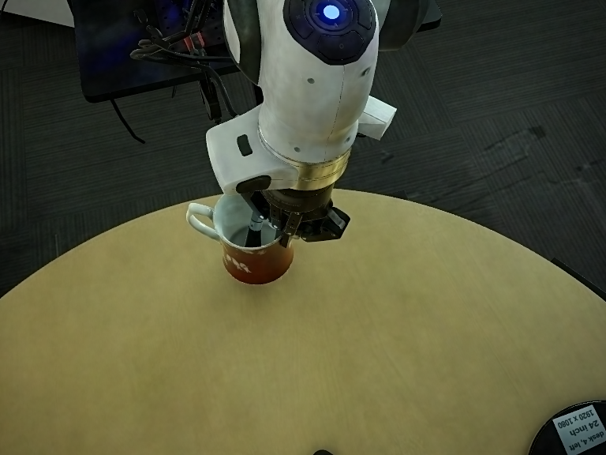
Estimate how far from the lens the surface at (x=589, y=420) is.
772 mm
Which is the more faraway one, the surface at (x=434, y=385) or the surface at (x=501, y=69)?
the surface at (x=501, y=69)
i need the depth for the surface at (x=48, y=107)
2046 mm
